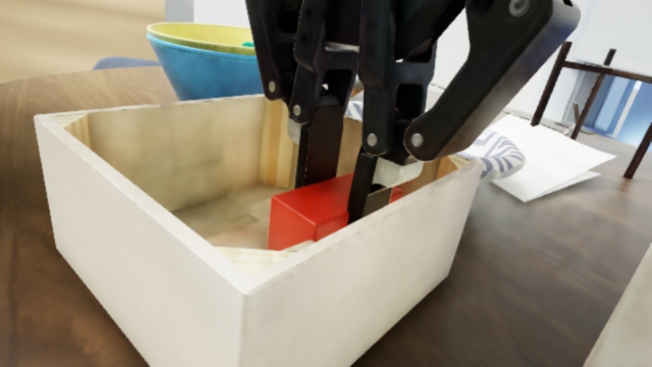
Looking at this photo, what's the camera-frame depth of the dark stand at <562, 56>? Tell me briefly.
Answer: 38.4 cm.
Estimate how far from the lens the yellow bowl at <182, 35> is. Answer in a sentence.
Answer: The depth is 43.6 cm.
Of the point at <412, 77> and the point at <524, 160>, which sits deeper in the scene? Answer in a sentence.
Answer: The point at <524, 160> is farther.
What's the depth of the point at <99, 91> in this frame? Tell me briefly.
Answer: About 41.7 cm.
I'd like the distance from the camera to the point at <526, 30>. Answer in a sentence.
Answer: The point at <526, 30> sits about 10.2 cm away.
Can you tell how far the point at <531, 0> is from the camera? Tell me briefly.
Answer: 10.0 cm, roughly.
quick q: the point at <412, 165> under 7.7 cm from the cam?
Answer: nope
